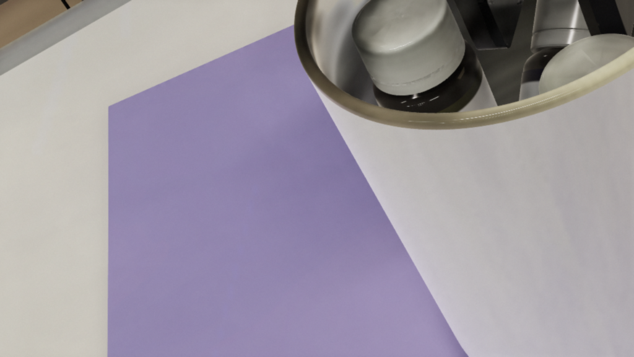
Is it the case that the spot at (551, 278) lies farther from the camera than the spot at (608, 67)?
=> yes
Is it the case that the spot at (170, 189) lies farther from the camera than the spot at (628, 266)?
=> yes
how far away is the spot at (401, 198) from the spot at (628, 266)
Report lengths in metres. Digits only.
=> 0.045
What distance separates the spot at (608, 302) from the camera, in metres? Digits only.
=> 0.215
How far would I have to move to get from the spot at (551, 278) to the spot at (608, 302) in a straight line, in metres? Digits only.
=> 0.014
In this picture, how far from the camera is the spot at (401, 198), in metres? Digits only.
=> 0.212
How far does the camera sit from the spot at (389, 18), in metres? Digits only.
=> 0.231
